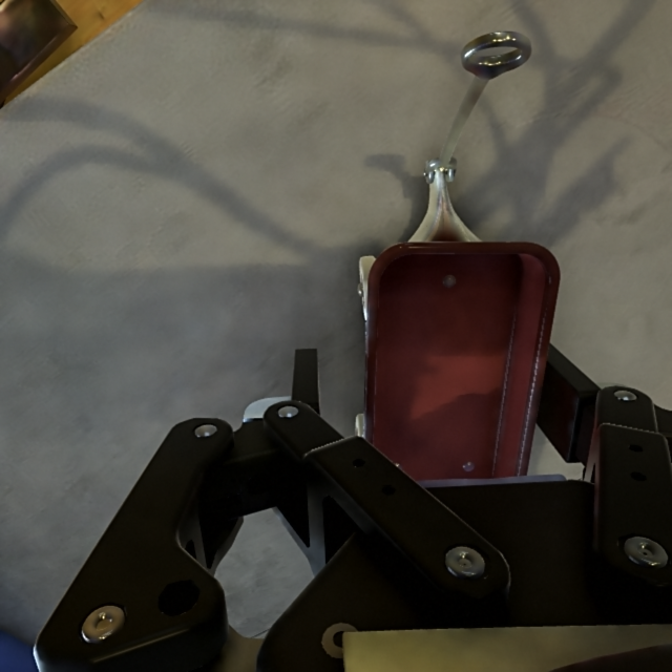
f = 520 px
Going by the hand-eye camera, the hand must shift toward point (51, 596) down.
Compared with the jaws, point (51, 596) is off to the left.
The forward distance from the fingertips along the approach axis to point (442, 104) is 1.5 cm.
The gripper, to aim squarely at point (442, 104), must move in the image up.
The straight-line distance between the gripper tips and point (7, 142) is 14.4 cm.
